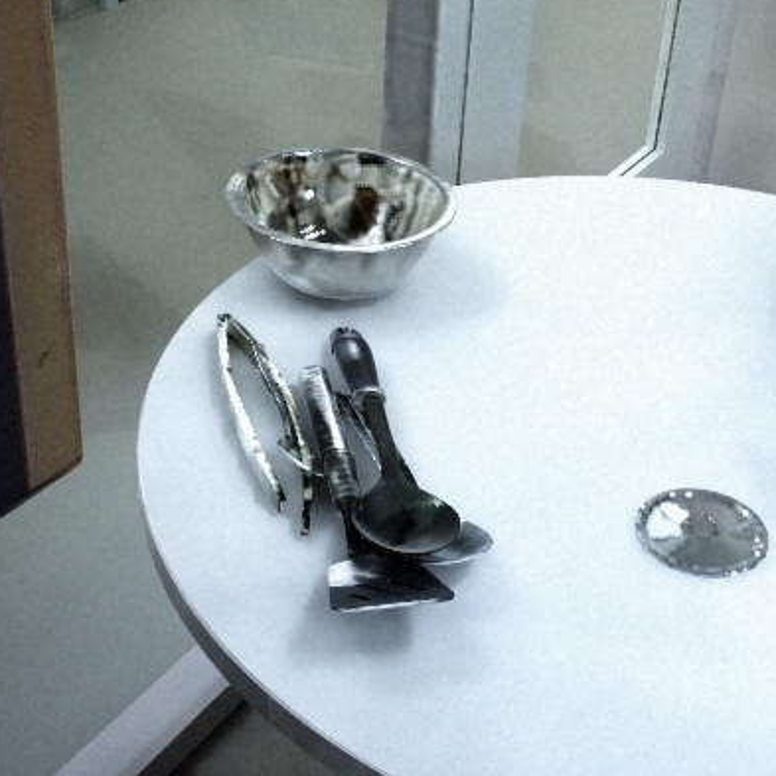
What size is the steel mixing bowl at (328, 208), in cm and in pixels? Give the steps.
Real span ≈ 17.5 cm
Edges: (240, 222), (449, 222)
Span in the image = 449 - 240 = 209 px
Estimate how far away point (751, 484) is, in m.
1.13
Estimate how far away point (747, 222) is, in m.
1.51
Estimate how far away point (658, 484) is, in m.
1.12
